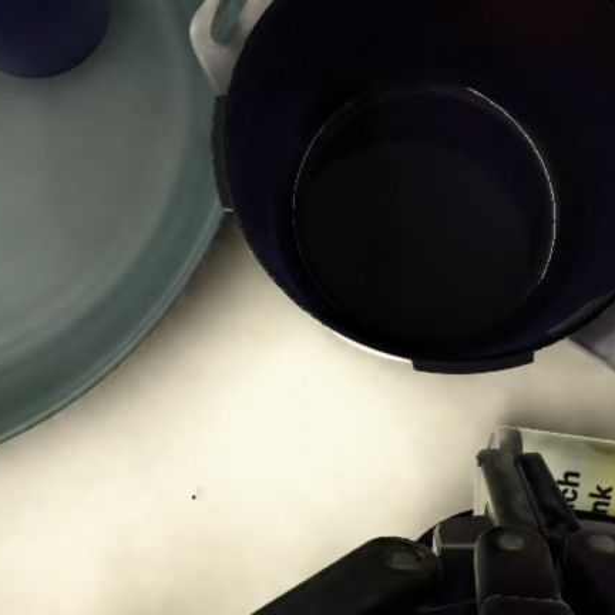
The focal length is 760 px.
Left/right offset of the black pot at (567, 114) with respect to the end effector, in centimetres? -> For the black pot at (567, 114): 3.3 centimetres to the right.
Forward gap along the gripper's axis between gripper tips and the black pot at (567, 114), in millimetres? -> 97 millimetres from the fingertips.
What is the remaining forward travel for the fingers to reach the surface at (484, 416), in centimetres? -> 8.9 centimetres in the pointing direction.
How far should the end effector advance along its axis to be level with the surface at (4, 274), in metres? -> Approximately 0.096 metres.
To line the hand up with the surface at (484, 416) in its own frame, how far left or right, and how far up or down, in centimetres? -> In the gripper frame, pointing the fingers straight at the surface at (484, 416) calls for a shift of 0.9 centimetres to the right and 1.6 centimetres down.
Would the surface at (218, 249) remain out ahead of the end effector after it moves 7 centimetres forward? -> yes
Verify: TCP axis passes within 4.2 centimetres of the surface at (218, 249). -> no
